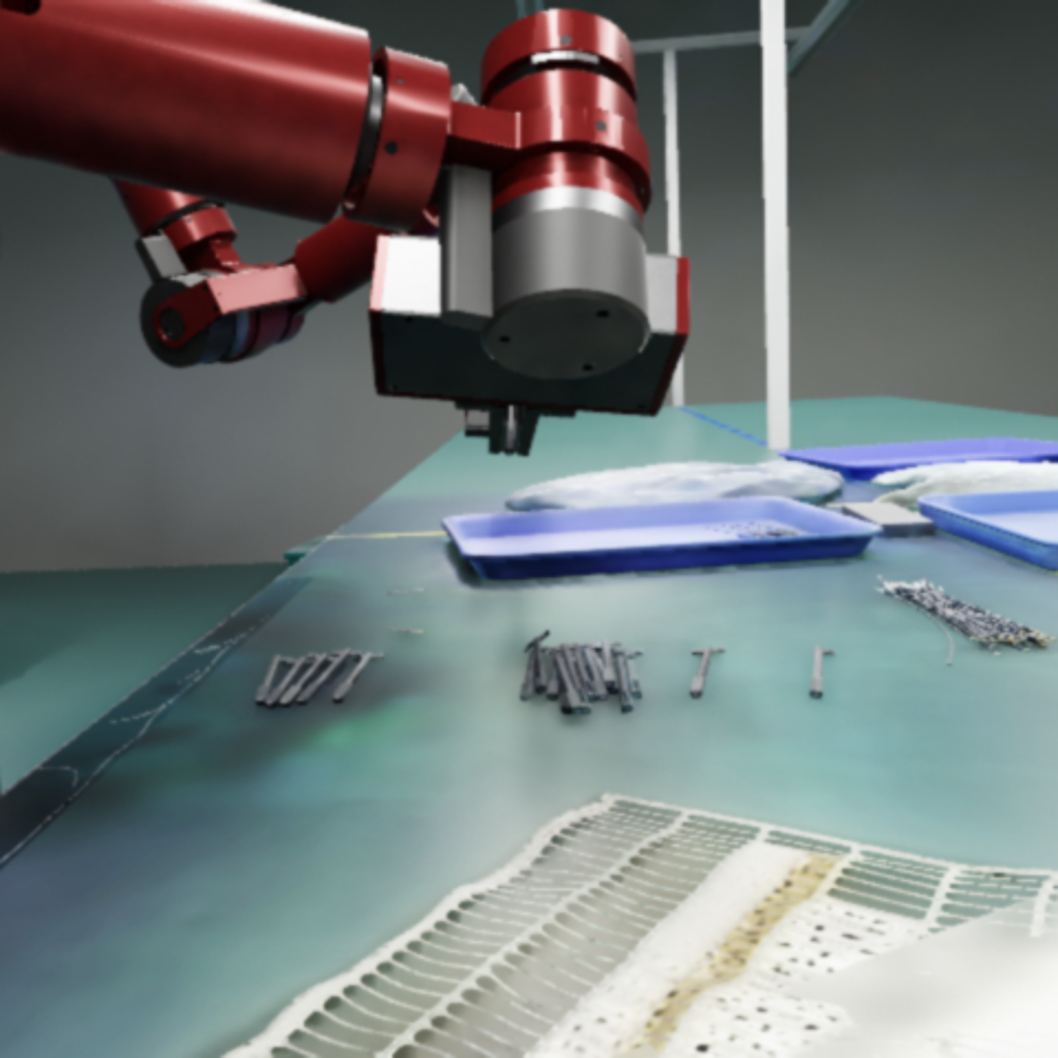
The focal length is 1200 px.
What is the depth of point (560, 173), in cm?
39.5
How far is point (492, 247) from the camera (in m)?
0.402
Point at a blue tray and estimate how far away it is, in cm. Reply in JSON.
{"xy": [609, 527], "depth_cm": 115.6}
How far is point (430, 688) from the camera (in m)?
0.640
